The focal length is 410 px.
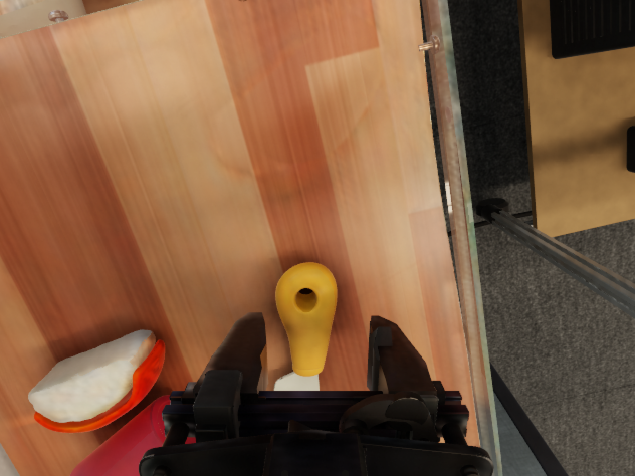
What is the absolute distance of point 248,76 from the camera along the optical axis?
6.24 inches

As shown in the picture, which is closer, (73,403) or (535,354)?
(73,403)

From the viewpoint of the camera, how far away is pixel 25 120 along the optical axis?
162 mm

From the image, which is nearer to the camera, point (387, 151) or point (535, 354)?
point (387, 151)

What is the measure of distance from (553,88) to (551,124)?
4.2cm

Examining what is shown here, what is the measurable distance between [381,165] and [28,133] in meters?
0.14

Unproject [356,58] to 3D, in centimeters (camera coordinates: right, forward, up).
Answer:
(1.5, 15.8, 6.9)

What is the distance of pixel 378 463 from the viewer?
11.5cm

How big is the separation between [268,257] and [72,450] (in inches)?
5.96

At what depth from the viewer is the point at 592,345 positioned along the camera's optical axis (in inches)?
32.37

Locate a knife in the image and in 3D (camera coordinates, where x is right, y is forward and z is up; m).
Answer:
(298, 318), at (-0.008, 0.176, -0.035)

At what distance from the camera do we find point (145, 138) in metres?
0.17

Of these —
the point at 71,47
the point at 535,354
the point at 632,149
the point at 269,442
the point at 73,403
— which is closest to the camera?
the point at 269,442

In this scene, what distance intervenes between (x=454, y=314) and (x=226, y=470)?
124 millimetres

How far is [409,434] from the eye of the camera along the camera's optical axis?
0.422 ft

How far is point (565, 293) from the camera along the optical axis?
78.3 cm

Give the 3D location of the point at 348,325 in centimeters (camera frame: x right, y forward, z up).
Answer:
(1.5, 19.5, -4.2)

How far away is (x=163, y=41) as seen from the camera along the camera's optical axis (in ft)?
0.51
